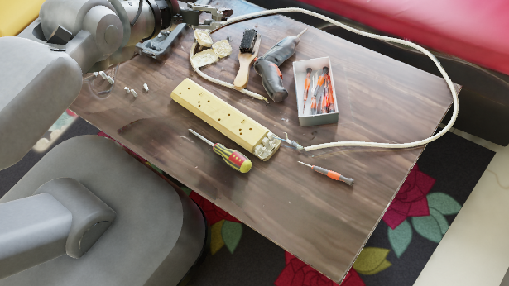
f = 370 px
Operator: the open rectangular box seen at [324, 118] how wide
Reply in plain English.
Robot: Edge to edge, the open rectangular box seen at [324, 118] spans 9.3 centimeters.
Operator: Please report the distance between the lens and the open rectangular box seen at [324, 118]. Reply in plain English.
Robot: Along the camera's viewing axis, the open rectangular box seen at [324, 118] is 80.6 centimeters out.
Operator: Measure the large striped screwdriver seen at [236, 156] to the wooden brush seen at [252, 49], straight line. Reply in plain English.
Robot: Measured point to point, the large striped screwdriver seen at [236, 156] and the wooden brush seen at [252, 49] are 31.2 centimeters apart.
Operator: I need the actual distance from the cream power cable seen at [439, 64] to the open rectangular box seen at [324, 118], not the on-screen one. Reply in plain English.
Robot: As the crow flies, the cream power cable seen at [439, 64] to the open rectangular box seen at [324, 118] is 29.5 centimeters.
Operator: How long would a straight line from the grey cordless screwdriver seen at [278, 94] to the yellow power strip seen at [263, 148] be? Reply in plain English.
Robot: Straight-line distance, the grey cordless screwdriver seen at [278, 94] to the yellow power strip seen at [263, 148]: 13.3 centimeters.
